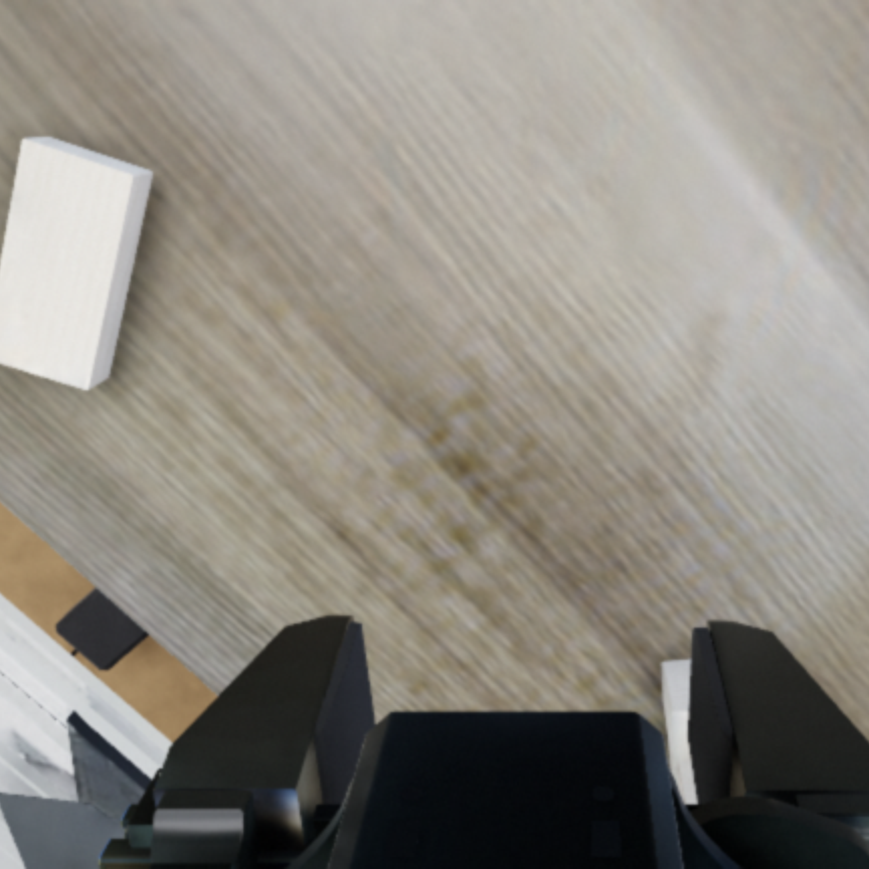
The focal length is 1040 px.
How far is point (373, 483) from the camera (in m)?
0.312
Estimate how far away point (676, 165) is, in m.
0.284
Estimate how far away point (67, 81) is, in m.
0.276
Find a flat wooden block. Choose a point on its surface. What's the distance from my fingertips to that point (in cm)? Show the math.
Where the fingertips would meet: at (532, 677), depth ≈ 16.9 cm
Flat wooden block: at (43, 266), depth ≈ 27.6 cm
Forward = object depth − fingertip depth = 27.6 − 16.9 = 10.7 cm
Right of the fingertips ≈ -13.3 cm
Down from the fingertips ≈ -8.4 cm
Distance = √(forward² + right² + down²) = √(10.7² + (-13.3)² + (-8.4)²) = 19.0 cm
